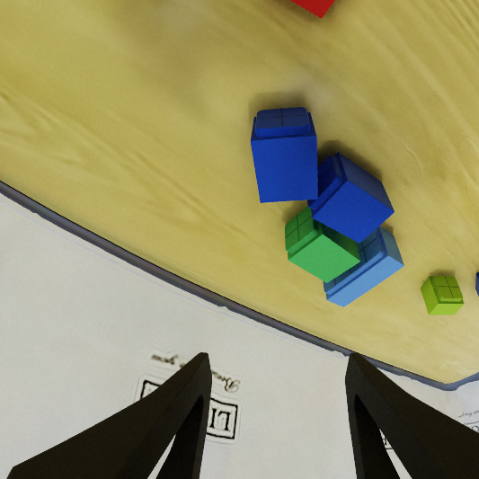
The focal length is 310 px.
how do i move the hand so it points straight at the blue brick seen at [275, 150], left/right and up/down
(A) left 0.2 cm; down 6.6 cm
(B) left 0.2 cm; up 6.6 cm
(B) left 0.2 cm; up 6.6 cm
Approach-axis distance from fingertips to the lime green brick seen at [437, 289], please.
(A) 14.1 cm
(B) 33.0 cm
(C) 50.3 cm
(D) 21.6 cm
(A) 14.1 cm
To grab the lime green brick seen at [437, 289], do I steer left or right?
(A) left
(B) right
(B) right
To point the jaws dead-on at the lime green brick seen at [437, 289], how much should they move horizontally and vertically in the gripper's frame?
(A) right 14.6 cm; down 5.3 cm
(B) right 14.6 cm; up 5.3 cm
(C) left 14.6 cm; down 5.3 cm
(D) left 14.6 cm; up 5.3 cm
(A) right 14.6 cm; down 5.3 cm
